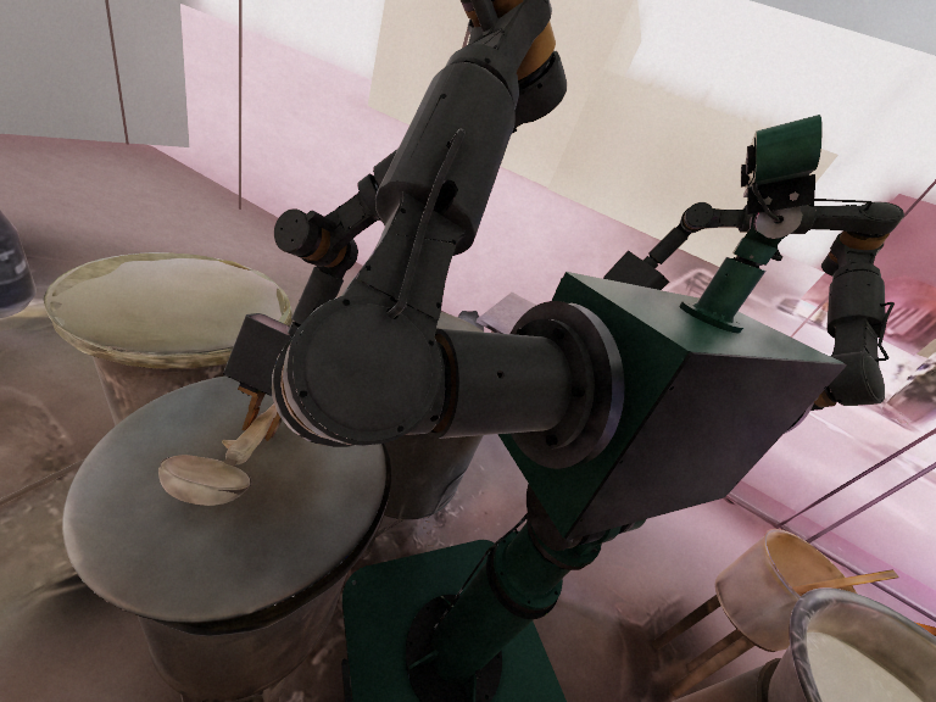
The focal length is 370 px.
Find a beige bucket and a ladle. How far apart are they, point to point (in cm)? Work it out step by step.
Beige bucket: at (794, 563), depth ≈ 113.0 cm
Ladle: at (211, 488), depth ≈ 39.1 cm
Offset in the image plane ≈ 137.2 cm
Depth offset = 113.0 - 39.1 = 73.9 cm
Straight-line distance = √(offset in the image plane² + depth offset²) = √(137.2² + 73.9²) = 155.8 cm
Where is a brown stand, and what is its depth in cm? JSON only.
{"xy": [734, 650], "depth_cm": 110.6}
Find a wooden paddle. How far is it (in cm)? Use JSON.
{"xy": [801, 590], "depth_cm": 108.0}
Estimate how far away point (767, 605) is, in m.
1.003
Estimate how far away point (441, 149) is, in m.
0.234
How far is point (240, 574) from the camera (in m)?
0.446
